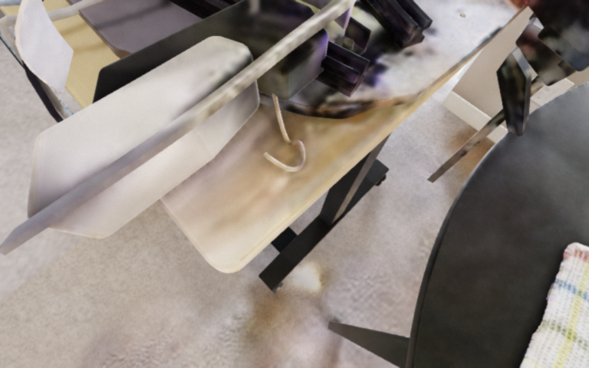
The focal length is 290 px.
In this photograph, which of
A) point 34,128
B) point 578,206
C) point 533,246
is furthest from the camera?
point 34,128

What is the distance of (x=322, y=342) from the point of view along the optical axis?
0.940m

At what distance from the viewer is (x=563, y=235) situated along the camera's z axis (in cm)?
31.8

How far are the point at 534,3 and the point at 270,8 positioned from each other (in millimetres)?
256

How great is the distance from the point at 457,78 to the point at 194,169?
1.568 meters

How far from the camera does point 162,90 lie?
0.507 feet

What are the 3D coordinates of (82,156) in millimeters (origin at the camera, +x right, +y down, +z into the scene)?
(-104, -14, 144)

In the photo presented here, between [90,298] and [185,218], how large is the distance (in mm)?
1044

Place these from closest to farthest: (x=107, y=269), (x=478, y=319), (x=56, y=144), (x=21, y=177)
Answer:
(x=56, y=144), (x=478, y=319), (x=107, y=269), (x=21, y=177)

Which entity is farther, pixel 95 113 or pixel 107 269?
pixel 107 269

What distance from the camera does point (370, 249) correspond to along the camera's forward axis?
3.496 feet

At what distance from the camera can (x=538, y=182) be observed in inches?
13.50

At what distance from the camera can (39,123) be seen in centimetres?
122.4

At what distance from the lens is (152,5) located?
251 millimetres

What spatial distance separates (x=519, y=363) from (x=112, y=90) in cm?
39.3

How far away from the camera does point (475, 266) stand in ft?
0.987

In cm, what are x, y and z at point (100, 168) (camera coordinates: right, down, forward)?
(-9.4, -0.8, 14.2)

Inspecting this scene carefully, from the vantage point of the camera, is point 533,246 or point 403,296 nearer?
point 533,246

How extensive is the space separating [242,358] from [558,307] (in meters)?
0.866

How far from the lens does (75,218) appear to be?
0.147 m

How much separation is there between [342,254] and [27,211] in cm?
99.3

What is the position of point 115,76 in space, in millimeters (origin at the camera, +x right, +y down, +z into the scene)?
(-108, -65, 178)
